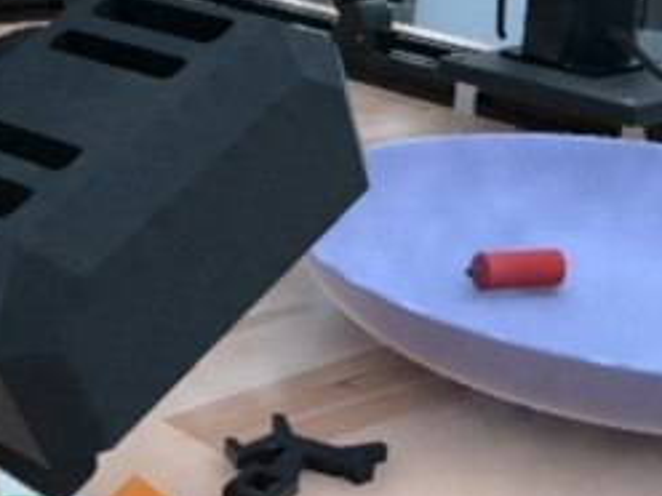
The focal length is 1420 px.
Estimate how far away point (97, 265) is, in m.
0.151
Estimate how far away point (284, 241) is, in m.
0.175
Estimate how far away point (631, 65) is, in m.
0.745
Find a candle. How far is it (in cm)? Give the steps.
Pixel: (484, 273)
Opposite edges: (465, 272), (565, 267)
Size in the image = sqrt((565 - 465)**2 + (272 - 267)**2) = 100 px
True size ~ 3.7 cm
Distance = focal length * true size / size in the image = 1420 * 3.7 / 100 = 52.5 cm
